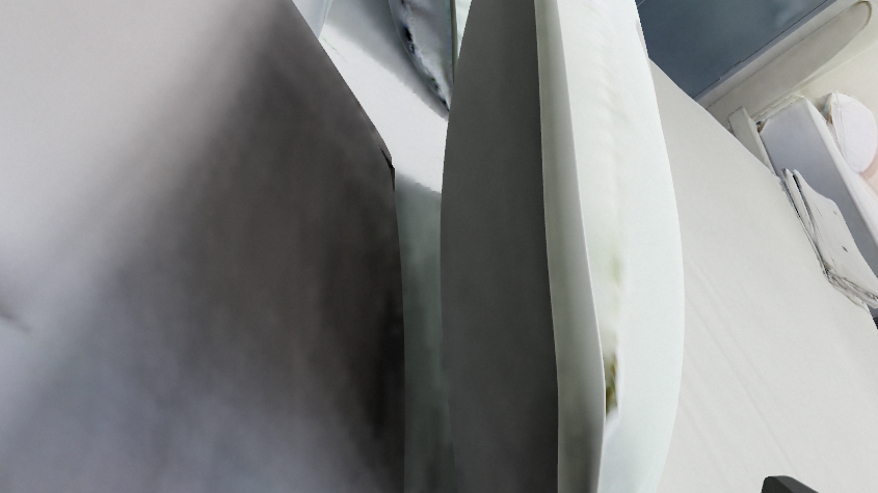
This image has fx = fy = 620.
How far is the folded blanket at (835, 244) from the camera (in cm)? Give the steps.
Physical span ≈ 35.8 cm
Edge pixels: (793, 170), (860, 288)
Span in the image = √((860 - 793)² + (288 - 170)²) = 136 px
Distance from the camera = focal length · physical span / span in the image = 620 · 35.8 / 136 = 163.2 cm
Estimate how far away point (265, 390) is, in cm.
20.0
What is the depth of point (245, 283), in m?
0.207
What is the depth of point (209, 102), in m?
0.217
